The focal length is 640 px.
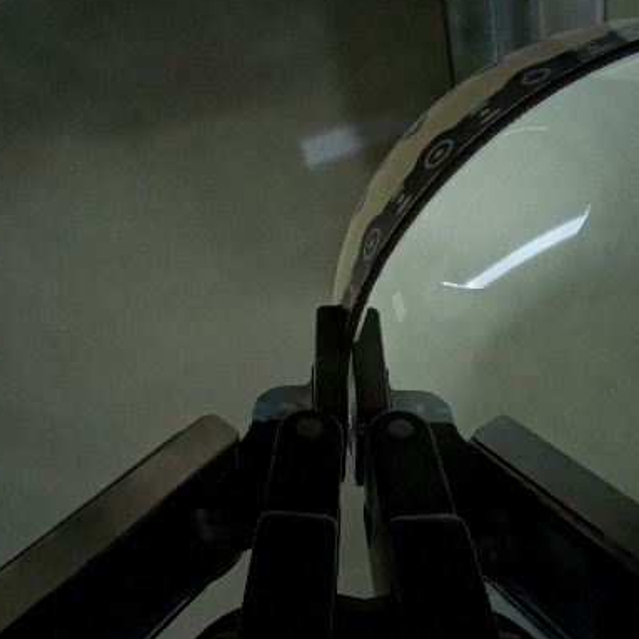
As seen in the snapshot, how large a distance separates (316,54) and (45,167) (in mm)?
91

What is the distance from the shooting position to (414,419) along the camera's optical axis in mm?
119

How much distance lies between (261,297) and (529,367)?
104 mm

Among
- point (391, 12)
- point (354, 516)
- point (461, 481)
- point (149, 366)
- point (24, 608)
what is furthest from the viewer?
point (354, 516)

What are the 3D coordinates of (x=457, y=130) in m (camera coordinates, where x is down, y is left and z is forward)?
(-0.038, -0.028, 0.128)

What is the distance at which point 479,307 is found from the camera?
23.5 cm

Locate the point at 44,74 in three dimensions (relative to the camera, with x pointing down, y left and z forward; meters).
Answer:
(-0.071, 0.079, 0.182)

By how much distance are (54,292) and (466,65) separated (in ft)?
0.527

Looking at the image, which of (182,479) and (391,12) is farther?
(391,12)

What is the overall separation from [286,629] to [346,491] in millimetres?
254

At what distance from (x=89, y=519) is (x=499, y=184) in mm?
163

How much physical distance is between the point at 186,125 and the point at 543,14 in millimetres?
128

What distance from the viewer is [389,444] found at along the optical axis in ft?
0.374

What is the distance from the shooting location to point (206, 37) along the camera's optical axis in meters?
0.187

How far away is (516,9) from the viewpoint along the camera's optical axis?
0.208 meters

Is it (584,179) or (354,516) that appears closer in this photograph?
(584,179)

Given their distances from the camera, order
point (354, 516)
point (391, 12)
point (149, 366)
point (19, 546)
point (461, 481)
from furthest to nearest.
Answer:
point (354, 516), point (19, 546), point (149, 366), point (391, 12), point (461, 481)

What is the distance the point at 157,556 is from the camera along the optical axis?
117 millimetres

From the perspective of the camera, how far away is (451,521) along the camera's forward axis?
0.318 ft

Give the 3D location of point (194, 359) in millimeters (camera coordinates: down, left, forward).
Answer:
(16, 50, 258)

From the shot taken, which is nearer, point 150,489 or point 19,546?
point 150,489

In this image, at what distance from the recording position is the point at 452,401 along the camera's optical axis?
226mm

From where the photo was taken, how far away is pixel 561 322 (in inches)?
9.39
